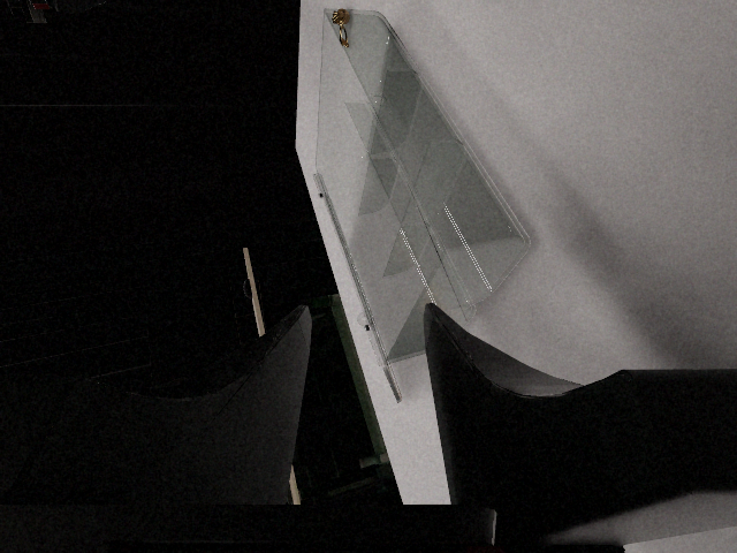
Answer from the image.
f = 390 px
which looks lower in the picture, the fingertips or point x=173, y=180 The fingertips are lower in the picture.
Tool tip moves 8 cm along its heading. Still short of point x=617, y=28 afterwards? Nope.
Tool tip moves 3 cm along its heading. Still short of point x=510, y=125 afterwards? Yep.
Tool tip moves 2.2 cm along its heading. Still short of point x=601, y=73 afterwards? Yep.
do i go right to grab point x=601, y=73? Yep.
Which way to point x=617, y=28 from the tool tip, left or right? Right, no doubt.
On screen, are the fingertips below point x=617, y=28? Yep.
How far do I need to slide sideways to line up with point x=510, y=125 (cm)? 6.2 cm to the right, roughly.
